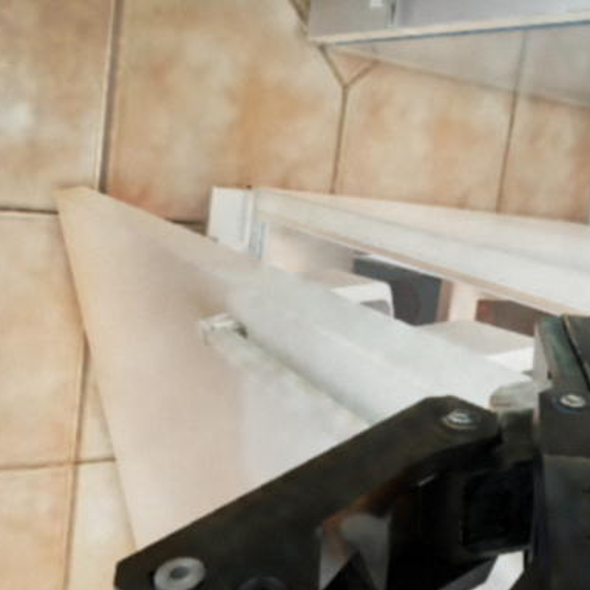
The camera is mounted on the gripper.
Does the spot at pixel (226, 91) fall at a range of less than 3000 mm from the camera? yes
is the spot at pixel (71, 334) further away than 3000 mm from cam no
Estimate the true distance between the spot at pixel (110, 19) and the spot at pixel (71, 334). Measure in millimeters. It's about 418 mm.
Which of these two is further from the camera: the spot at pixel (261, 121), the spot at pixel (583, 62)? The spot at pixel (261, 121) is further.
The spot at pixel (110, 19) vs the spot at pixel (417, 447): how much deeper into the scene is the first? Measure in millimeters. Just about 930 mm.
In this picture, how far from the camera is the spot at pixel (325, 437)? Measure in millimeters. Maybe 458 mm.
